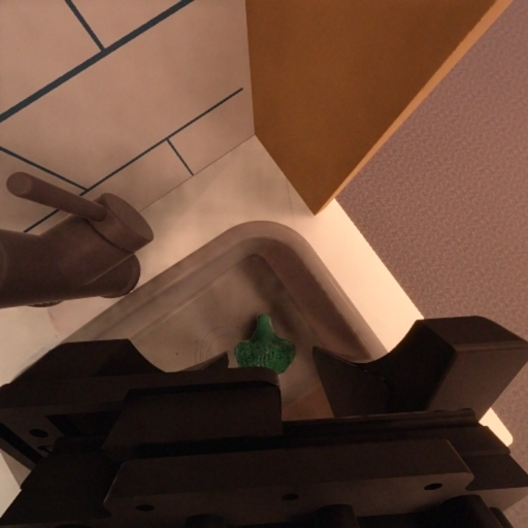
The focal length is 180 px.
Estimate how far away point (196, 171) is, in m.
0.13
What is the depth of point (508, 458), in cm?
2.9
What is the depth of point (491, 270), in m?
0.77
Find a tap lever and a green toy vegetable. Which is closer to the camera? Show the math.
Tap lever: at (110, 221), depth ≈ 7.9 cm
Green toy vegetable: at (279, 354), depth ≈ 14.6 cm
Depths: 7.9 < 14.6
Closer: tap lever
